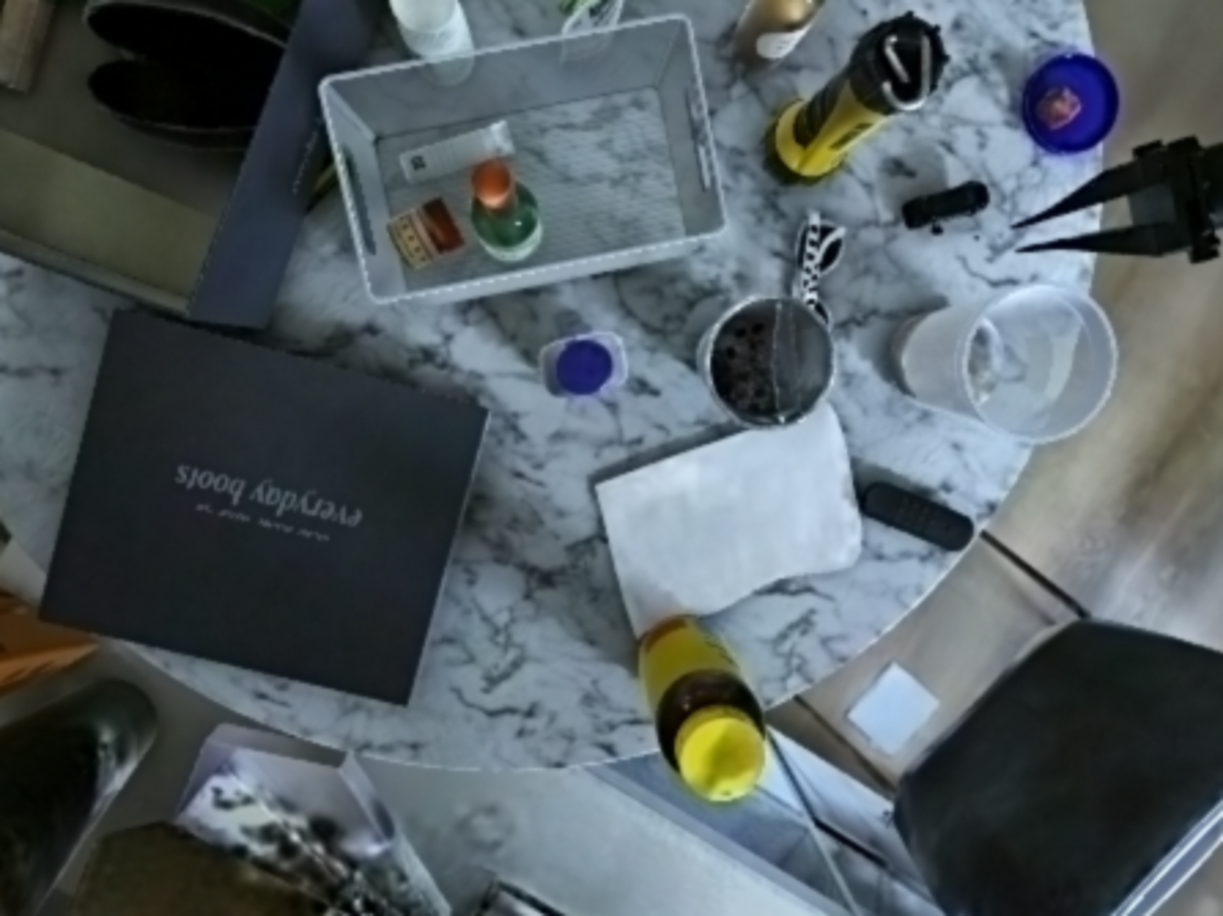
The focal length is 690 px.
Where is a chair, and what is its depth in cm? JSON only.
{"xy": [1133, 810], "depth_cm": 66.1}
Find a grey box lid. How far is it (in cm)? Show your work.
Pixel: (294, 486)
Endpoints: (77, 463), (452, 557)
Size in the image = √((452 − 77)² + (557 − 463)²) = 387 px
True size ≈ 30.7 cm
Distance from the camera = focal length × true size ÷ size in the image = 690 × 30.7 ÷ 387 = 54.7 cm
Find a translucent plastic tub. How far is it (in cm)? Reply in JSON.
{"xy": [999, 374], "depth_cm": 59.8}
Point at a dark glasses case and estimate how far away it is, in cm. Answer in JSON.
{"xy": [174, 97], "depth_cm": 55.4}
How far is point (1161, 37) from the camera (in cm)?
135.7
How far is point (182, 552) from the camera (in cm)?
55.8
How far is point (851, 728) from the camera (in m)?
1.44
